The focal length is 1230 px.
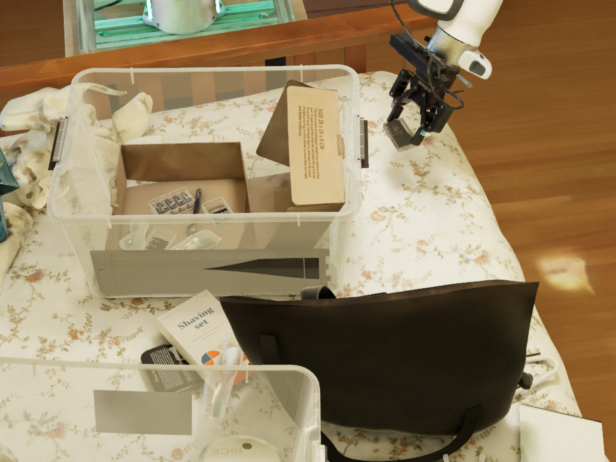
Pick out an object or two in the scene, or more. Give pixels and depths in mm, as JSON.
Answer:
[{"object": "black tote bag", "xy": [393, 370], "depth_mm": 1916}, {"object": "dark wedge", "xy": [280, 264], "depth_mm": 2204}]

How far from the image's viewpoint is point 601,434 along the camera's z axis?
2.051 meters

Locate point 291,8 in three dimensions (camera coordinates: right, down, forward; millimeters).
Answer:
(-37, -504, 2776)

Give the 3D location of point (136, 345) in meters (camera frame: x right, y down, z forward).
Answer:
(-0.308, 0.206, 2.210)

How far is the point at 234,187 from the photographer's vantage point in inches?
97.75

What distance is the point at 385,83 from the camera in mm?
2708

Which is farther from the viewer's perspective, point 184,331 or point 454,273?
point 454,273

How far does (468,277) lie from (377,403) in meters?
0.427

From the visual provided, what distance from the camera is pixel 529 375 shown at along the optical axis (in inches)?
78.66

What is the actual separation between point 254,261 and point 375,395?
1.239ft

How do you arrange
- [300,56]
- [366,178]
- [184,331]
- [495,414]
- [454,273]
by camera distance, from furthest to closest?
[300,56], [366,178], [454,273], [184,331], [495,414]

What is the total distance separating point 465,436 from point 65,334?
75.0 centimetres

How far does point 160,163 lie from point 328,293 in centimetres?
57.7

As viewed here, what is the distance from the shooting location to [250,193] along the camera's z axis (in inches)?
97.22

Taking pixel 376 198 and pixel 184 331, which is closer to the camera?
pixel 184 331

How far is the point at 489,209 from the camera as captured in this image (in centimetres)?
247.2

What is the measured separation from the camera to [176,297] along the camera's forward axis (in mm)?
2298

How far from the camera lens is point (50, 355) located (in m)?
2.188
